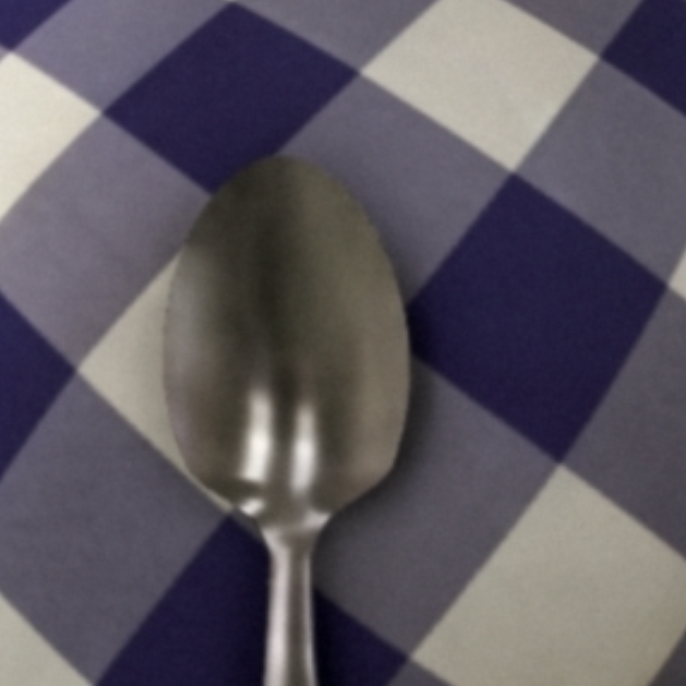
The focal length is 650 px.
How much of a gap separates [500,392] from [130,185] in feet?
0.283

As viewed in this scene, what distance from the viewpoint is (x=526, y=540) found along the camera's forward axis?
109 mm

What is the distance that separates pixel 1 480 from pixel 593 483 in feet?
0.371

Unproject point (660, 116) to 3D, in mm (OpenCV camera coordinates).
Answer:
(76, -54, 136)

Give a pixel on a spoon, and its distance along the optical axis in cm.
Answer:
(296, 243), 10.8 cm

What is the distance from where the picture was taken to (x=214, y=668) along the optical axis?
10.3cm

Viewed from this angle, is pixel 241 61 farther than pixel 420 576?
Yes

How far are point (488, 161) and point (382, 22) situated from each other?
45 mm

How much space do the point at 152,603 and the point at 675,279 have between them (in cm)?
12.1

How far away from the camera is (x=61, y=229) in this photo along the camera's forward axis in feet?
0.419

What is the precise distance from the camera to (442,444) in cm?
11.5

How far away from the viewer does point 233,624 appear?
10.6 centimetres

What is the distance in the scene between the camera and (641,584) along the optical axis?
0.107 meters

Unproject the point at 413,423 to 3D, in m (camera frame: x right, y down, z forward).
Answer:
(0.013, 0.014, 0.116)

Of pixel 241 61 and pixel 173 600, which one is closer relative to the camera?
pixel 173 600

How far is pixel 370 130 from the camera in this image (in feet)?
0.438

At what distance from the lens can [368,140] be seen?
5.22 inches
